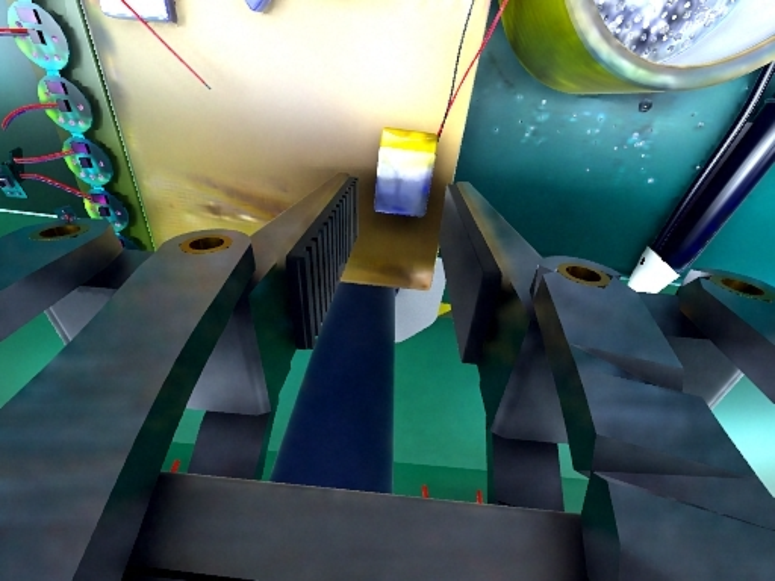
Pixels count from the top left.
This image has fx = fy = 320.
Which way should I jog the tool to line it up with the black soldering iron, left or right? Right.
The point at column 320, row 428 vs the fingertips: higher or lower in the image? Lower.
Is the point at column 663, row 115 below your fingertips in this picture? No.
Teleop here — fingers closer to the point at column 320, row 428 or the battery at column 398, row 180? The battery at column 398, row 180.
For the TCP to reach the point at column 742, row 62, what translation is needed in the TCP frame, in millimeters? Right: 95 mm; up: 41 mm; forward: 8 mm.
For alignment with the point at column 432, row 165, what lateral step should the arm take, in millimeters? Right: 11 mm.
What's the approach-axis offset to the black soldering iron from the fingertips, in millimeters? Approx. 50 mm.
